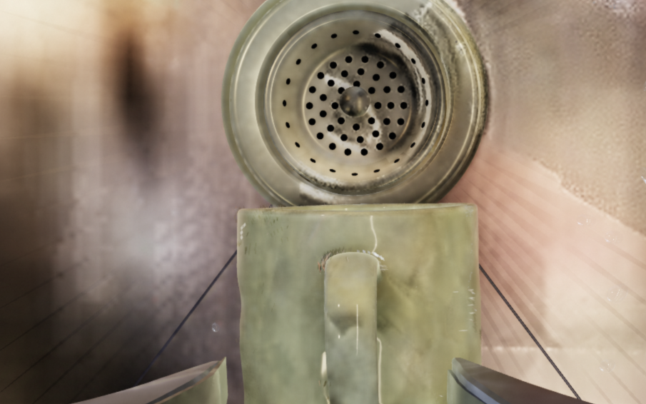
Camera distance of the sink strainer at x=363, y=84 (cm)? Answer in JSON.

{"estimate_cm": 33.7}

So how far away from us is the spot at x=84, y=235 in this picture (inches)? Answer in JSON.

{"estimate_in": 12.8}

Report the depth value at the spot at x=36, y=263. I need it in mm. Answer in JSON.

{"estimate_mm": 326}

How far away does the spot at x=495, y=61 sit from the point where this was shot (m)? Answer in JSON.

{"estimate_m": 0.307}

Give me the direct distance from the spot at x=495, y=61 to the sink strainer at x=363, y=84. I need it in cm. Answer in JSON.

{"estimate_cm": 6.3}

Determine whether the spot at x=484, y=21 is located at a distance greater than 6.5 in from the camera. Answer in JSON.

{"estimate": true}

